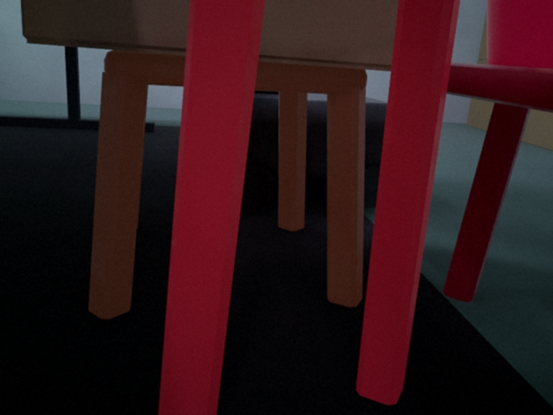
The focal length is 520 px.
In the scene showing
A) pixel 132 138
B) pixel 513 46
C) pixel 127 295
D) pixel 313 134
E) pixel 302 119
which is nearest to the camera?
pixel 513 46

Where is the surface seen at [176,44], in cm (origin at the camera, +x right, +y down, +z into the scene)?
(-11.3, -18.5, 59.0)

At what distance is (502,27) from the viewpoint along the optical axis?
0.598 metres

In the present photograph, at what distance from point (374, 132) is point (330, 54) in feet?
1.875

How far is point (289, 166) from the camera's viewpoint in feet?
3.339

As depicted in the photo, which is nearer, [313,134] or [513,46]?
[513,46]

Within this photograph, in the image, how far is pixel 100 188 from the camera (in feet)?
2.156

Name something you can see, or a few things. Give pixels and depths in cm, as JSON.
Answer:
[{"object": "low stool", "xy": [348, 218], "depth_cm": 72.8}]

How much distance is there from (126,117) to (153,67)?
0.223ft

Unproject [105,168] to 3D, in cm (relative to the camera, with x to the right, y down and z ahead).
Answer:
(-21.3, -4.8, 64.7)

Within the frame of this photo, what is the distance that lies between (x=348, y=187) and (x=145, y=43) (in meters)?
0.321

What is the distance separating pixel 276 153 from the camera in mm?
1136

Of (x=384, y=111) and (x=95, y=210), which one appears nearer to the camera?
(x=95, y=210)

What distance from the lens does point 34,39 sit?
0.561m

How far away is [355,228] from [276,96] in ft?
1.843

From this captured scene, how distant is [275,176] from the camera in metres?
1.152

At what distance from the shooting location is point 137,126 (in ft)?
2.124

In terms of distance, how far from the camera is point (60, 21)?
559 millimetres
